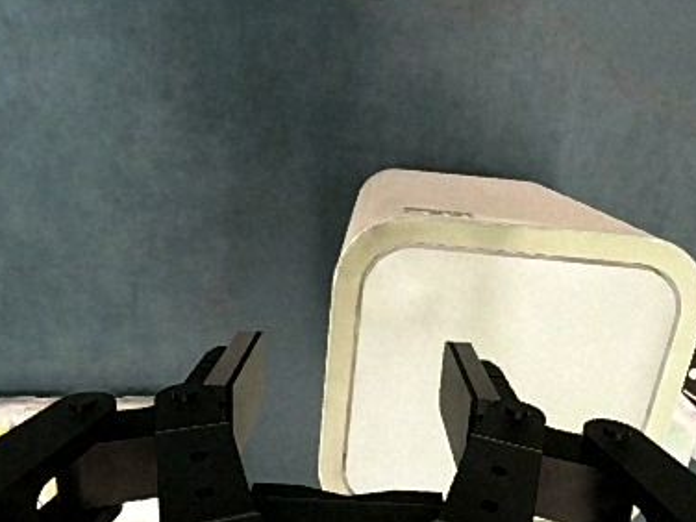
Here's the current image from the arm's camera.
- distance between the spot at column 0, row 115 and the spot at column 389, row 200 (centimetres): 27.0
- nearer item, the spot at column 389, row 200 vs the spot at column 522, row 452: spot at column 522, row 452
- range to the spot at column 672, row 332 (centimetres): 20.1
